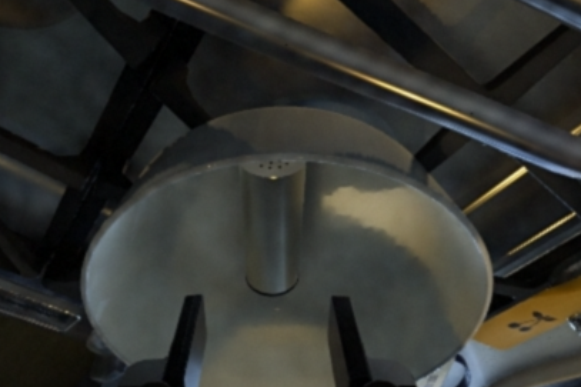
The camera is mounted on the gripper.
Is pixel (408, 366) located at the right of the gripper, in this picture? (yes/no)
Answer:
yes
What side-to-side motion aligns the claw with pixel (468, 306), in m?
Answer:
right: 0.093m
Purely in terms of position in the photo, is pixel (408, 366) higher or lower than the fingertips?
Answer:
lower
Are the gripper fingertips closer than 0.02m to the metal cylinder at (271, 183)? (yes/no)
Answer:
no
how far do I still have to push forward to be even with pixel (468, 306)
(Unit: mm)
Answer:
30mm
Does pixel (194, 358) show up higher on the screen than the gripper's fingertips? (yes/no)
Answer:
no
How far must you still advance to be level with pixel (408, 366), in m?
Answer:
0.039m
